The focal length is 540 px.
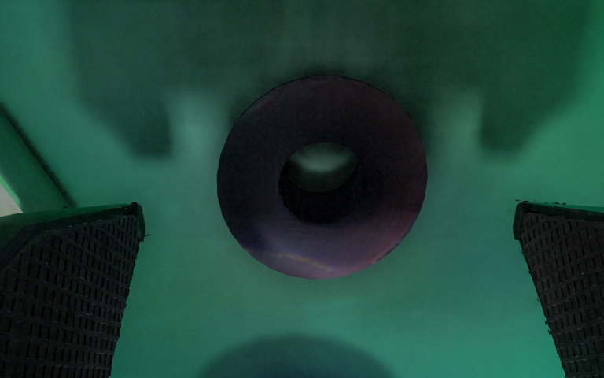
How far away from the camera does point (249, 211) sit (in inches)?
3.35

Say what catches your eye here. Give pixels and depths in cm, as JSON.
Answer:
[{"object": "black spool", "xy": [374, 222], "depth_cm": 8.7}]

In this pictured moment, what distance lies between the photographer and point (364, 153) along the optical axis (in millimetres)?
82

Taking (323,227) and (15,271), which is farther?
(323,227)

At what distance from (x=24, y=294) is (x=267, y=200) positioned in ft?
0.145

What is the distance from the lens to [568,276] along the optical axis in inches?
2.44

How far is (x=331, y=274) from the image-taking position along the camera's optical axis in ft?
0.297

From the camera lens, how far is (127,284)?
0.070m

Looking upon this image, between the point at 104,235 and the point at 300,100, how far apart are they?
33 mm

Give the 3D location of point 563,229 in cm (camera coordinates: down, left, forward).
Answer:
(0.5, -3.0, 6.3)

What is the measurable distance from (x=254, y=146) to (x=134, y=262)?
24 millimetres

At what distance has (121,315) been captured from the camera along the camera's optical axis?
2.67 inches

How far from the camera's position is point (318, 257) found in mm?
89

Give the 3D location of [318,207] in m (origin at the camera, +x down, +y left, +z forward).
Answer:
(0.003, -0.003, 0.094)

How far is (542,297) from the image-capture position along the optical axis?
6.9 centimetres

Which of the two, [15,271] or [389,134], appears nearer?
[15,271]

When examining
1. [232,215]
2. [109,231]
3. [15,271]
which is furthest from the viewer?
[232,215]
